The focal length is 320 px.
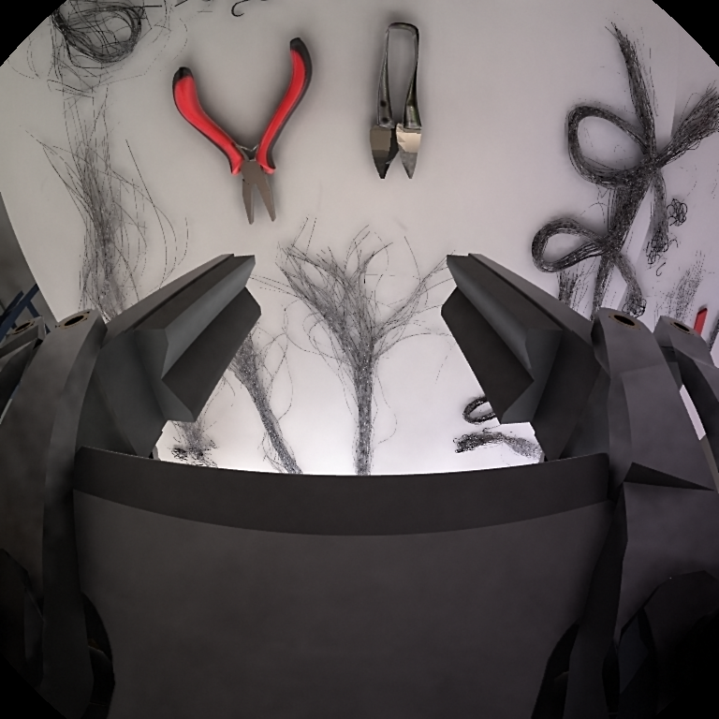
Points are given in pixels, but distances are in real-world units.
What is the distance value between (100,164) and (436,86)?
23.9 centimetres

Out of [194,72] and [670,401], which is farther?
[194,72]

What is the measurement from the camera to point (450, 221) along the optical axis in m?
0.199

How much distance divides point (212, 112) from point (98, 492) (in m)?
0.218

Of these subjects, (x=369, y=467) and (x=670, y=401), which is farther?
(x=369, y=467)

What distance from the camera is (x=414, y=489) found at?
2.1 cm

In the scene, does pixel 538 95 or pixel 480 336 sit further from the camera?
pixel 538 95

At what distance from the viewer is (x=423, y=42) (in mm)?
116

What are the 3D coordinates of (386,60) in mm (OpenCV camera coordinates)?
(14, -160, 118)

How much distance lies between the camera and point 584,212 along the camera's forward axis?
18.3 centimetres

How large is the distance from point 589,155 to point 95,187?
1.209ft

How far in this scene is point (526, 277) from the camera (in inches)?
8.94

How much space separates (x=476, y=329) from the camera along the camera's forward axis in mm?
79

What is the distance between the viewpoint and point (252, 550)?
0.017 meters

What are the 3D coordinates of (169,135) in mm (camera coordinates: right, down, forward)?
(-125, -148, 148)

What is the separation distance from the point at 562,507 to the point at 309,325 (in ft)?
0.830

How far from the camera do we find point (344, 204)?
19.2cm

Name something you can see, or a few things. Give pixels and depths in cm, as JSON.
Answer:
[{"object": "red handled pliers", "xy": [216, 134], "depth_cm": 14.4}, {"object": "dark thread snips", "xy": [393, 143], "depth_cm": 16.0}]
